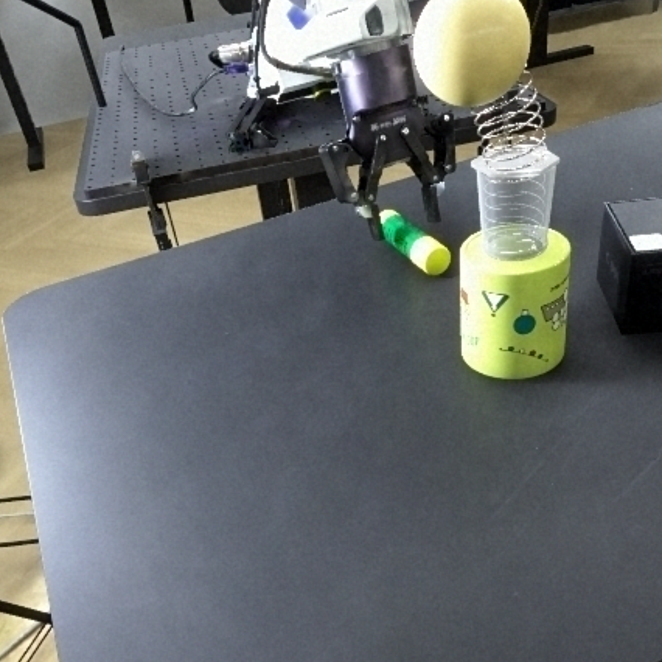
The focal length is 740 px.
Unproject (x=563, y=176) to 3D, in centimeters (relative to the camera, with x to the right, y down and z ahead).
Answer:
(28.2, -18.4, 92.3)

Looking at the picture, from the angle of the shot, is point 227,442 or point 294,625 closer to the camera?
point 294,625

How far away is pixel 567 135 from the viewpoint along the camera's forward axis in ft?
3.392

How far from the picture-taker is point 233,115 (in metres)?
1.214

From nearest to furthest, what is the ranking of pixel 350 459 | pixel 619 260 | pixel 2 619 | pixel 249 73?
pixel 350 459
pixel 619 260
pixel 249 73
pixel 2 619

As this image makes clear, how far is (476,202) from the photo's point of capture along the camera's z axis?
35.14 inches

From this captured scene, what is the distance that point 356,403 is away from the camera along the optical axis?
598mm

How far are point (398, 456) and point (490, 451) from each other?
67 mm

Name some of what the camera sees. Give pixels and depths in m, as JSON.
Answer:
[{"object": "yellow green mug", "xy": [524, 300], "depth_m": 0.557}]

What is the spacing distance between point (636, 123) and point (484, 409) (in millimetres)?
650

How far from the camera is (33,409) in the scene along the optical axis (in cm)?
65.3

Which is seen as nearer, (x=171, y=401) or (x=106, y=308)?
(x=171, y=401)

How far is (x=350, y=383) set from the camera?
0.623 metres

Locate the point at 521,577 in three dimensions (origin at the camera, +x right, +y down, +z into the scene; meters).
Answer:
(0.115, 0.149, 0.431)

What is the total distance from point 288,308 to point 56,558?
336mm

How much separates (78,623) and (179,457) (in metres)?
0.154

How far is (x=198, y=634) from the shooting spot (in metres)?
0.427

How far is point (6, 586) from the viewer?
1.445 meters
